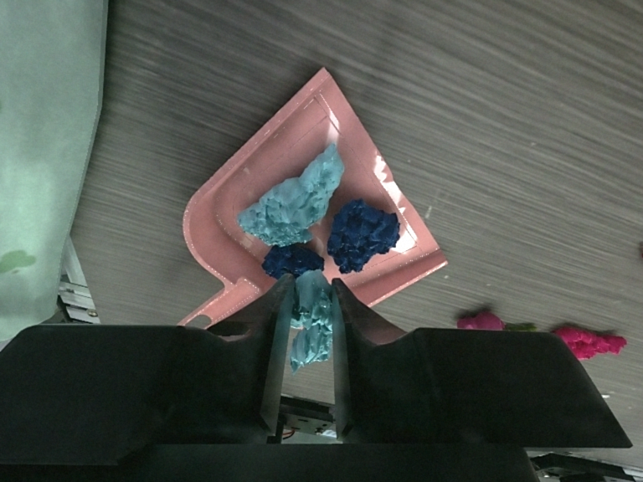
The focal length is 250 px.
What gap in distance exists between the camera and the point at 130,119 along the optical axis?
0.142 meters

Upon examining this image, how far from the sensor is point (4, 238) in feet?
0.508

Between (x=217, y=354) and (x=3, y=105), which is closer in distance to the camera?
(x=217, y=354)

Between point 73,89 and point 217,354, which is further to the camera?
point 73,89

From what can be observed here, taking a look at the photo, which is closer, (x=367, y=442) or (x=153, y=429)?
(x=153, y=429)

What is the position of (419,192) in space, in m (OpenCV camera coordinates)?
(0.062, -0.031, 0.159)

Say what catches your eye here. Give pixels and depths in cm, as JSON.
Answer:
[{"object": "navy paper scrap", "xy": [359, 225], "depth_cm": 15.2}, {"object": "light blue paper scrap", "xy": [311, 337], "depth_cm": 15.3}]

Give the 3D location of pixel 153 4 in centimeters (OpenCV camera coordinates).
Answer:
(-7.4, -10.4, 11.1)

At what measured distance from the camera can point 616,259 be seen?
0.598 ft

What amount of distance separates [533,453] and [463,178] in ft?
1.986

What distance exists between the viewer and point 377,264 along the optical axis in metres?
0.195

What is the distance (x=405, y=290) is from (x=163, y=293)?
0.725ft

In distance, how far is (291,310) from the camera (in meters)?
0.137

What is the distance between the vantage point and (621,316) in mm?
220

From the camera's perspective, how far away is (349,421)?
0.237ft

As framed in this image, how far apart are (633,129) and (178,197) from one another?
0.859 ft

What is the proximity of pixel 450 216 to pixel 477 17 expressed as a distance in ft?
0.331

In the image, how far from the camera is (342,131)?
0.446 feet
